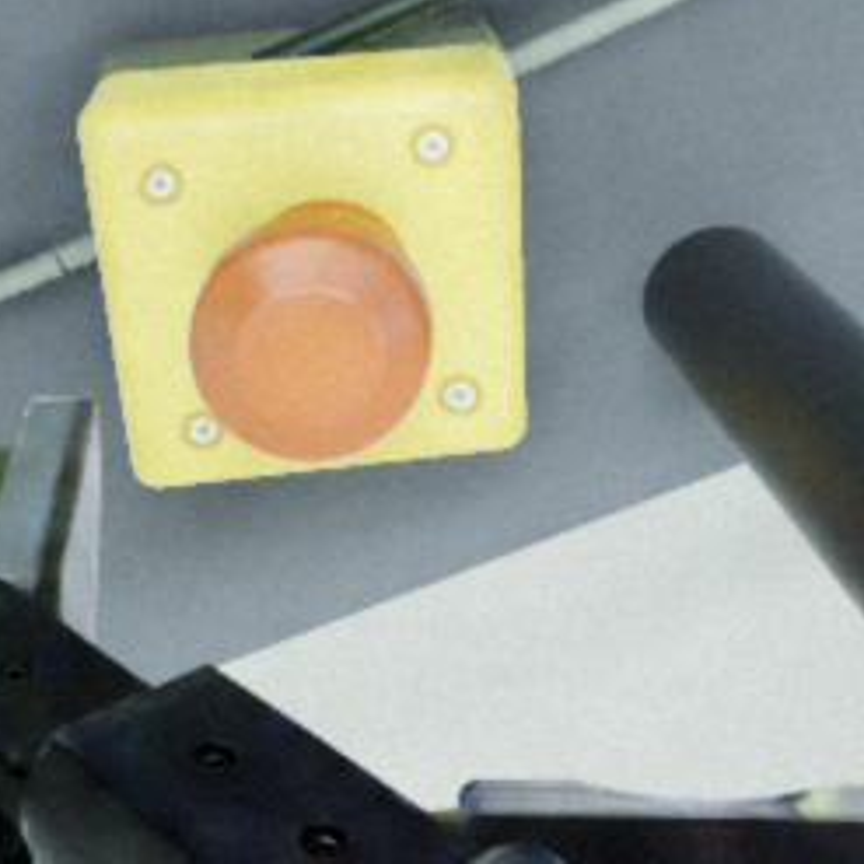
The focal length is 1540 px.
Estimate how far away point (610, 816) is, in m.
0.094
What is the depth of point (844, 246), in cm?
32.4
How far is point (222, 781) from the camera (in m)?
0.086
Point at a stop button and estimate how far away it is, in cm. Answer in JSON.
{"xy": [274, 320], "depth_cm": 22.8}
